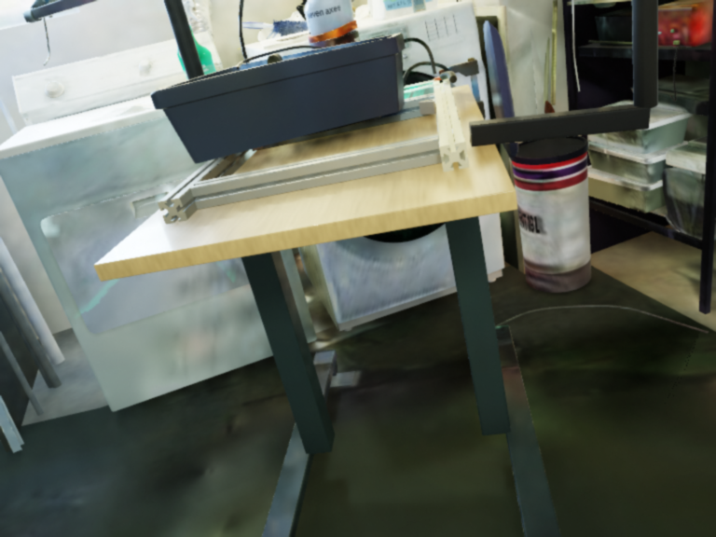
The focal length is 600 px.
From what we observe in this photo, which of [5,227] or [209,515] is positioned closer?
[209,515]

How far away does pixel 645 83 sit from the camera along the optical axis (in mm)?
942

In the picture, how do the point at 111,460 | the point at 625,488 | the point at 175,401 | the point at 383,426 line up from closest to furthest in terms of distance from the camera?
the point at 625,488 → the point at 383,426 → the point at 111,460 → the point at 175,401

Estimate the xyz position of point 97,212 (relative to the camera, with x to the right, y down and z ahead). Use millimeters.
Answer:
(-783, -169, 1805)

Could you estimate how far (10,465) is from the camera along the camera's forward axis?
195.0 centimetres

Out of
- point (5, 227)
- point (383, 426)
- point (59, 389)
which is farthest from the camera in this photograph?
point (5, 227)

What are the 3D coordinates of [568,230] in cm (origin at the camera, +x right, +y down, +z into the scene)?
(72.8, -13.1, 208.0)

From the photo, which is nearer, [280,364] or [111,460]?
[280,364]

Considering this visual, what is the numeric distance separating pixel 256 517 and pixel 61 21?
205.4cm

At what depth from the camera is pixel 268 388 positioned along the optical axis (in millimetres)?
2036

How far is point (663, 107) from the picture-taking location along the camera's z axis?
2002 millimetres

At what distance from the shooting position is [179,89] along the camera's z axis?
1.113 m

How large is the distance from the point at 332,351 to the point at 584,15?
142.2 centimetres

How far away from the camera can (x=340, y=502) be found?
1518mm

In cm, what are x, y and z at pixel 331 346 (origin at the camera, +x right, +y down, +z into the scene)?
(-9.7, 28.4, 219.3)

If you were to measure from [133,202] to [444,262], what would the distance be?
3.559 ft

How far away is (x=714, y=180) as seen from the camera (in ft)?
5.616

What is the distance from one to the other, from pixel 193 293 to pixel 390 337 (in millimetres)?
703

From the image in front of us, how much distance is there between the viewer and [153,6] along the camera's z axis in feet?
8.135

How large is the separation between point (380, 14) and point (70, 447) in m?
1.757

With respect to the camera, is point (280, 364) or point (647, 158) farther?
point (647, 158)

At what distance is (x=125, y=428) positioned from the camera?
200.3cm

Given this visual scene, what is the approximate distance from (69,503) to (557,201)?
1.779 metres
